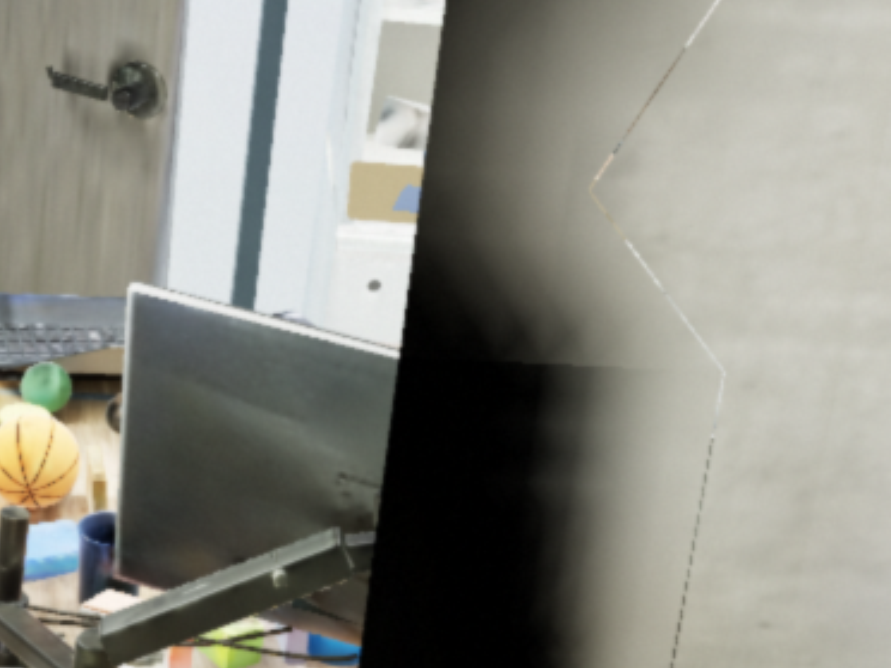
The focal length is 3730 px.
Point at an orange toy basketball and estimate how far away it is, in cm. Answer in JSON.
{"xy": [37, 453], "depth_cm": 453.4}
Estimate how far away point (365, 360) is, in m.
3.940
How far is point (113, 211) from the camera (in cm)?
576.7
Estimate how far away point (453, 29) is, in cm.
332.8
